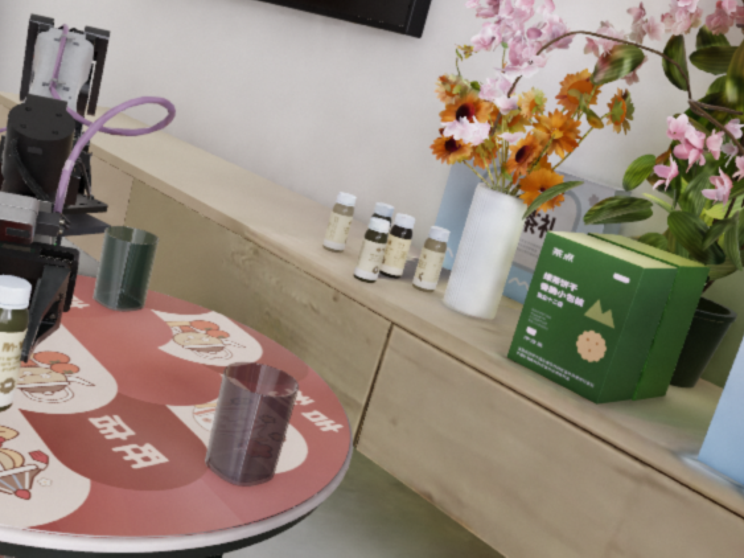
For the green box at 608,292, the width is 17 centimeters.
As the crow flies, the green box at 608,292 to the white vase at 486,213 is 30 centimeters.
